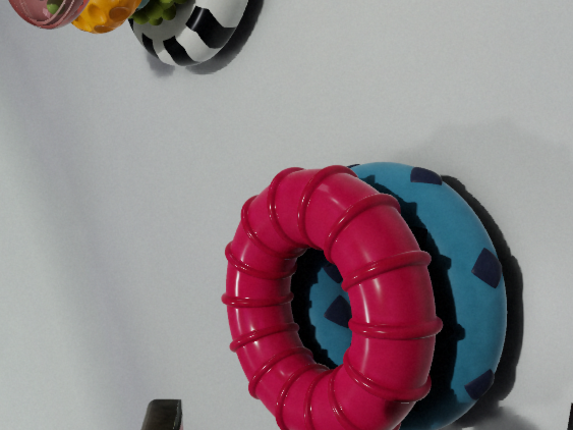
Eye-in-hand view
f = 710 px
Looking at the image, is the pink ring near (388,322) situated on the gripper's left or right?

Right

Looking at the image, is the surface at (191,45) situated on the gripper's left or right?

Left

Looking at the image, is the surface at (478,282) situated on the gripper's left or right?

Right

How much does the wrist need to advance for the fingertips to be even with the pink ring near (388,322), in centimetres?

About 3.5 centimetres

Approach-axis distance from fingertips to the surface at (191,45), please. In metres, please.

About 0.182 metres

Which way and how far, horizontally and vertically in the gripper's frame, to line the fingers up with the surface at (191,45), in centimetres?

Left 4.8 centimetres; up 9.6 centimetres

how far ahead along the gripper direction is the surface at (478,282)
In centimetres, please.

About 4.8 centimetres

